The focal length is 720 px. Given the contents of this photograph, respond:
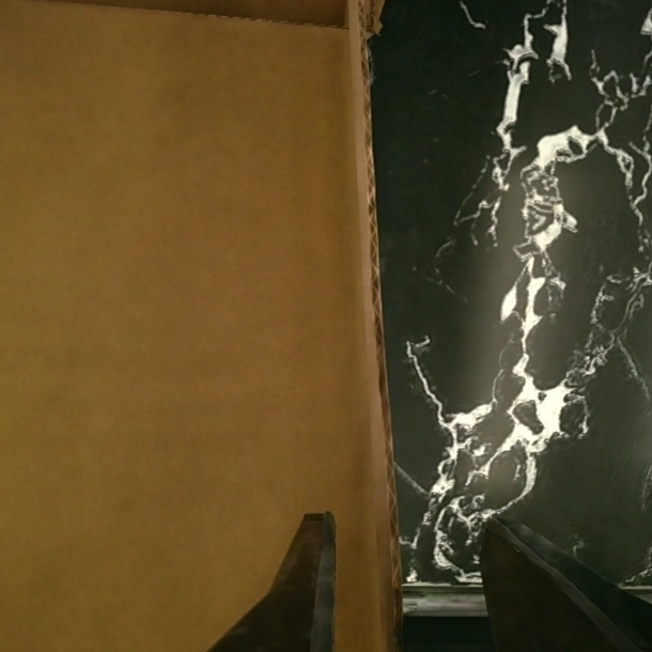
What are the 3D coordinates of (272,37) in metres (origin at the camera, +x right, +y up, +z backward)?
(-0.016, 0.084, -0.208)

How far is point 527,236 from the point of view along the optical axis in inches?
11.96

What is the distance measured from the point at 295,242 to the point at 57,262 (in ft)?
0.188

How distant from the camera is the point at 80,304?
16.5 centimetres

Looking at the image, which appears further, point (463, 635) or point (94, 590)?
point (463, 635)

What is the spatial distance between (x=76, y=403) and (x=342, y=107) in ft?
0.355

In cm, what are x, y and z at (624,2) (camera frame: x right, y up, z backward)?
(11.7, 12.7, -28.3)

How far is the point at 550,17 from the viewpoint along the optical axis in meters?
0.281

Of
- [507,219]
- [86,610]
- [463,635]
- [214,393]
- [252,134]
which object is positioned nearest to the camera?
[86,610]

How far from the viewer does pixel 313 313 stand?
0.566 ft

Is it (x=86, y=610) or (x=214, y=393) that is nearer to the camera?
(x=86, y=610)

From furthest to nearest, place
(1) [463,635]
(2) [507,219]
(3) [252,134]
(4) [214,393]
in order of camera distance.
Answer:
(1) [463,635] > (2) [507,219] > (3) [252,134] > (4) [214,393]

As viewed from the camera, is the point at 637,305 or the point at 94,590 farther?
the point at 637,305

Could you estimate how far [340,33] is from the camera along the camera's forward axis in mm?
213

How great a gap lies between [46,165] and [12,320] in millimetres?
43

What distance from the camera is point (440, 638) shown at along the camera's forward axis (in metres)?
0.338

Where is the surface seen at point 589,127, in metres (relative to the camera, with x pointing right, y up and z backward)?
(0.108, 0.081, -0.294)

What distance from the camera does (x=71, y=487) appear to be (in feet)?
0.484

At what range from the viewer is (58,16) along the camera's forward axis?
7.90 inches

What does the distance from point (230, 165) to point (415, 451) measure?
0.182 meters

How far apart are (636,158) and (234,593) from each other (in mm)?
249

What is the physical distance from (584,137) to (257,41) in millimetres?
154

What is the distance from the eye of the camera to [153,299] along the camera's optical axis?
16.8cm
